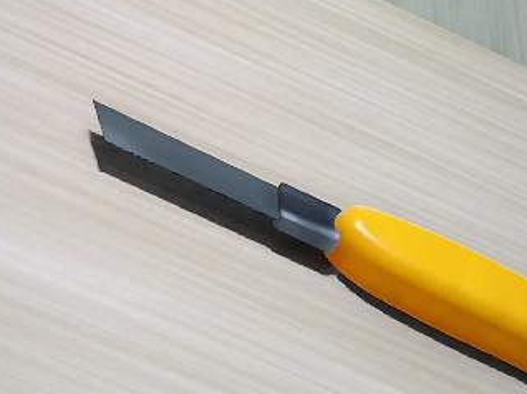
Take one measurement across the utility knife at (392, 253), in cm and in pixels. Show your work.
Physical span ~ 2.4 cm
Edges: (373, 296), (407, 221)
Apparent span = sqrt((407 - 373)**2 + (296 - 221)**2) = 82 px
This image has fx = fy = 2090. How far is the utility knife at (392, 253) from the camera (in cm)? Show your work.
Distance = focal length * physical span / apparent span = 2090 * 2.4 / 82 = 61.2 cm
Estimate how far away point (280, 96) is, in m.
0.648
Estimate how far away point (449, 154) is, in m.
0.665
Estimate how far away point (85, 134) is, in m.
0.589
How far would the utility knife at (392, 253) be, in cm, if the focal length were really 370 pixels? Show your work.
Distance = focal length * physical span / apparent span = 370 * 2.4 / 82 = 10.8 cm
